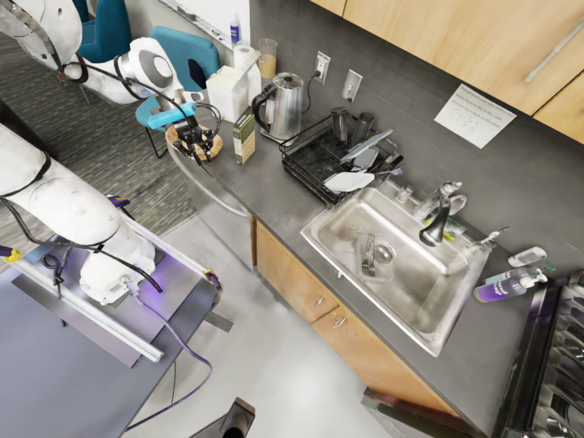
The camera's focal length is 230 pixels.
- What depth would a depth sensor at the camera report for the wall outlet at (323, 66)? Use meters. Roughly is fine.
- 0.98 meters
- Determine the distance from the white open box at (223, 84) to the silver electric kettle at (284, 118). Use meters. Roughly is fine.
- 0.29 meters
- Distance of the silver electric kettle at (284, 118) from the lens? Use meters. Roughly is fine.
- 0.94 meters
